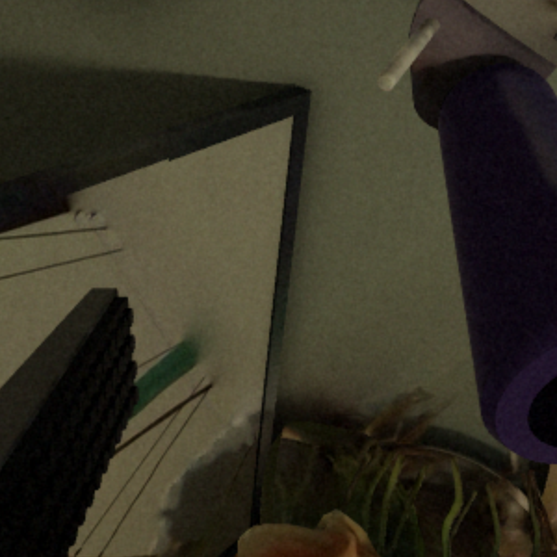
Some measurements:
> Estimate the true distance between the purple hollow cylinder at x=546, y=396 and the point at x=286, y=478. Answer in a sentence.
My estimate is 45.6 cm.
> Judging by depth only, is the purple hollow cylinder at x=546, y=396 nearer to the viewer than the point at x=49, y=127?
Yes.
> Camera-wise, the point at x=286, y=478 or the point at x=140, y=214, which is closer? Answer in a sentence.
The point at x=140, y=214 is nearer the lens.
